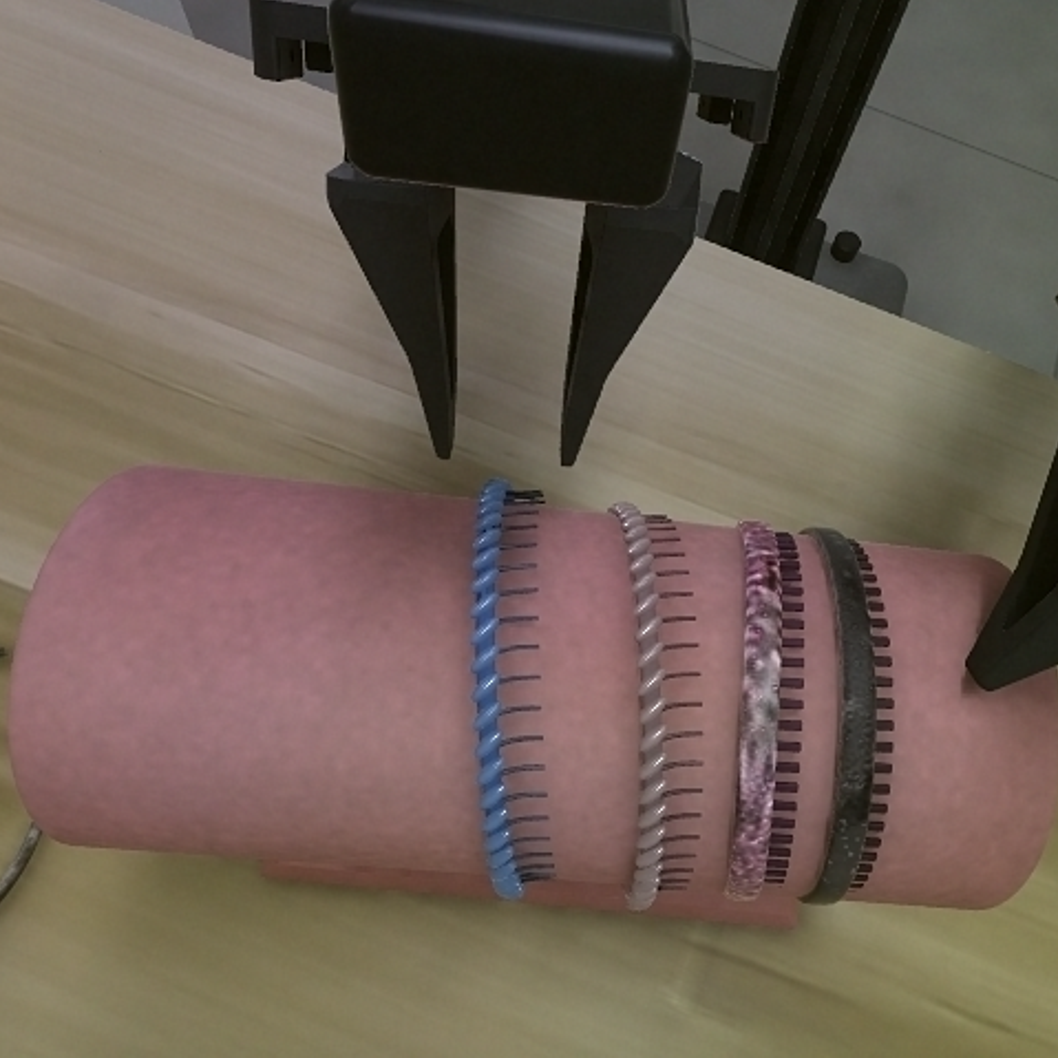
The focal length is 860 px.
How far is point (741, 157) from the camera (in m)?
1.611
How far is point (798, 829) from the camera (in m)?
0.232
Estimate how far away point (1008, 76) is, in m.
1.802
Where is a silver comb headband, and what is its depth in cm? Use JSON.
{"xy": [648, 692], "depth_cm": 22.0}
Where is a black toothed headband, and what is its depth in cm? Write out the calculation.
Position in the image: (860, 756)
Edge pixels: (844, 894), (846, 539)
Span in the image = √((846 - 844)² + (894 - 539)²) = 355 px
Actual span ≈ 9.9 cm
Depth = focal length · actual span / span in the image = 860 · 9.9 / 355 = 24.0 cm
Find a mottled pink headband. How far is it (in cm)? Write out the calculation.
Position in the image: (765, 553)
Edge pixels: (761, 889), (772, 528)
Span in the image = √((772 - 761)² + (889 - 528)²) = 361 px
Actual span ≈ 10.0 cm
Depth = focal length · actual span / span in the image = 860 · 10.0 / 361 = 23.8 cm
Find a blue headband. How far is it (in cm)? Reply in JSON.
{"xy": [502, 869], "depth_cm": 23.0}
